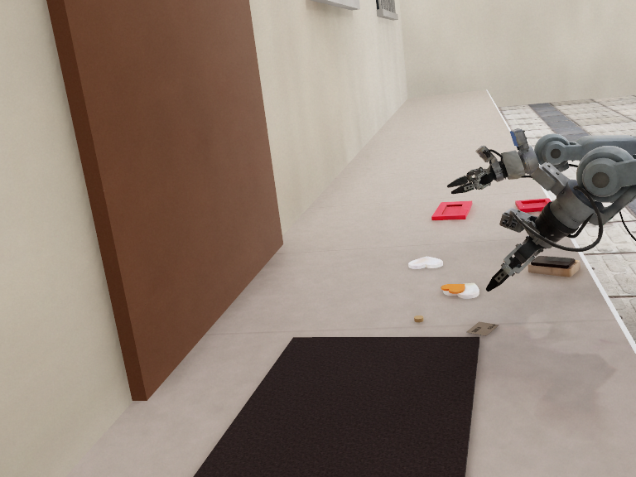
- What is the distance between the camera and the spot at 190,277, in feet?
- 4.8 feet.
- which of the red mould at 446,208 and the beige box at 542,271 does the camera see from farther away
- The red mould sits farther back.
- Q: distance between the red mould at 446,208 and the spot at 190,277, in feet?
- I get 3.8 feet.
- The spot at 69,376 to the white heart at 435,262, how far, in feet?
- It's about 3.3 feet.
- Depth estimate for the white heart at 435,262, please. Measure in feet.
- About 5.8 feet.
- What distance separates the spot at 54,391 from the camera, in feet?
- 3.4 feet or so.
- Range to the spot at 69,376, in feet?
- It's roughly 3.5 feet from the lens.
